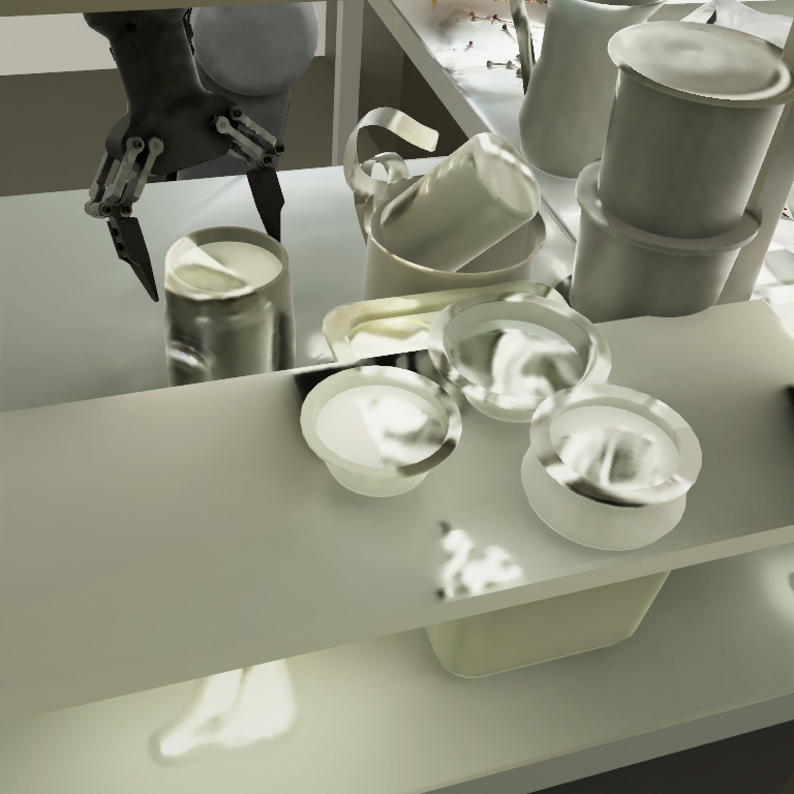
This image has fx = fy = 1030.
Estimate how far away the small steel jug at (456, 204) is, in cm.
75.4
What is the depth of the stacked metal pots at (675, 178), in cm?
65.7
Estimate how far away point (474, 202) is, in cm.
72.2
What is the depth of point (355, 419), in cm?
55.3
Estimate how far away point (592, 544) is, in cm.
52.4
